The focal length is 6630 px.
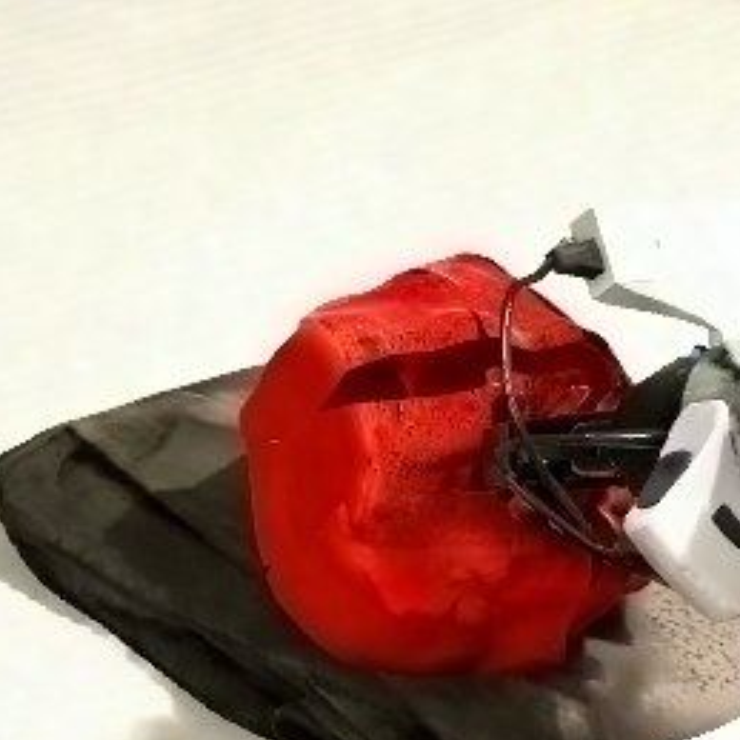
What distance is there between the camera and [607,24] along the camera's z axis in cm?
371.5

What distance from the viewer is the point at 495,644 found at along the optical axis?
9.875 feet

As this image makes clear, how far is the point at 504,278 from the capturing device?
3.069m

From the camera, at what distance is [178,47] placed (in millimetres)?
3585

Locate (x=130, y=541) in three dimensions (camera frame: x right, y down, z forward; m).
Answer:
(-0.110, 0.079, 3.047)

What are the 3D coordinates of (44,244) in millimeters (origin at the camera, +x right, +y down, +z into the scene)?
(-165, -64, 3360)

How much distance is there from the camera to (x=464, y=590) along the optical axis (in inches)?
117.33

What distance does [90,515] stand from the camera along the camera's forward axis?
3063 mm

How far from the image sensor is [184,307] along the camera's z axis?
131.12 inches

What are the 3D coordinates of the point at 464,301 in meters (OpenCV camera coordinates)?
(0.043, -0.031, 3.027)

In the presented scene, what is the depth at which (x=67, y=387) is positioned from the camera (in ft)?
10.614

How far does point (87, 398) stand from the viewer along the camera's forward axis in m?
3.228
